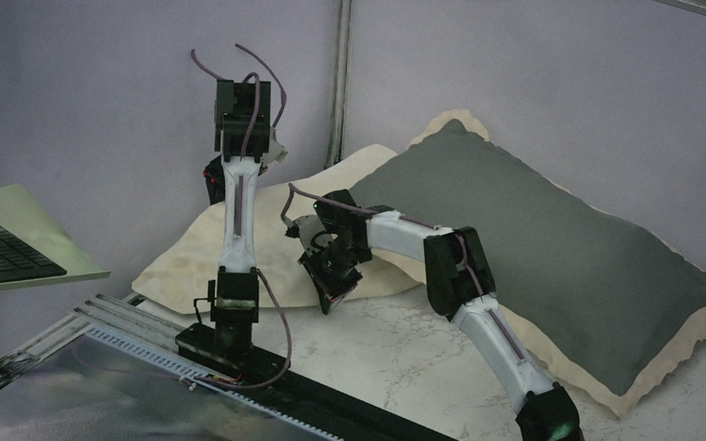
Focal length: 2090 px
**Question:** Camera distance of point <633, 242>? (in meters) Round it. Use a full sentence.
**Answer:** Along the camera's viewing axis, point <633, 242> is 3.6 m out.

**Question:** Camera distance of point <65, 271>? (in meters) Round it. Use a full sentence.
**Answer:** Along the camera's viewing axis, point <65, 271> is 3.1 m out.

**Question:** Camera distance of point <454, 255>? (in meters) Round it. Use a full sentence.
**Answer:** Along the camera's viewing axis, point <454, 255> is 3.3 m out.

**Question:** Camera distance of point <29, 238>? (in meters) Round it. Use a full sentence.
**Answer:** Along the camera's viewing axis, point <29, 238> is 3.2 m out.

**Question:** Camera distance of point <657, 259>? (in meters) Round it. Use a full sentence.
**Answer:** Along the camera's viewing axis, point <657, 259> is 3.6 m out.

